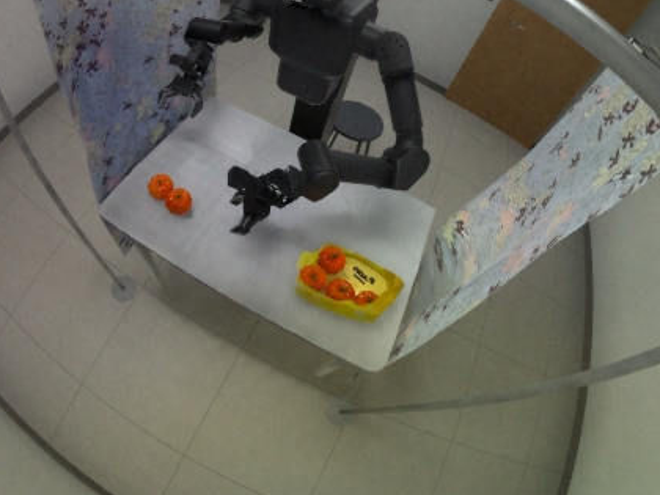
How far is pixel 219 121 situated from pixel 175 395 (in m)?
1.214

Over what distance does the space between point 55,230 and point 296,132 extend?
1.500 meters

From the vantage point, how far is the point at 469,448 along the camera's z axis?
1577mm

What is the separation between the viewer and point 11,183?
1.588 meters

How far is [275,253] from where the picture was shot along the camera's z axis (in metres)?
1.037

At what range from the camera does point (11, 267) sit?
139.0 centimetres

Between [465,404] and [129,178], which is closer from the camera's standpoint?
[465,404]

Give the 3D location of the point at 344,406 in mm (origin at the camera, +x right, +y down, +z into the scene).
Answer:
(71, 766, 1556)

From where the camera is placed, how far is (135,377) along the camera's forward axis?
1382 millimetres

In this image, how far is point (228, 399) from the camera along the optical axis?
145.6 cm

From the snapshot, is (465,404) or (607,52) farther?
(465,404)

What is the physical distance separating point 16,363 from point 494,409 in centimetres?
262.7

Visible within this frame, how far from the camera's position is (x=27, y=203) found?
1572 millimetres

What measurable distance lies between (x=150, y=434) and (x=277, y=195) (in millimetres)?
1271

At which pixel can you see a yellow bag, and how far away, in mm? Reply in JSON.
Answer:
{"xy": [363, 271], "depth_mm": 1077}

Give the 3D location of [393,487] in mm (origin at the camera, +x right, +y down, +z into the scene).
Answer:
(310, 1192, 1415)

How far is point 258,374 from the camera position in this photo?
154.5 centimetres

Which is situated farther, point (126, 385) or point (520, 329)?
point (520, 329)

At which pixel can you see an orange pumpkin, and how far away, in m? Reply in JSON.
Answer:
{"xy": [340, 286], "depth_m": 0.972}
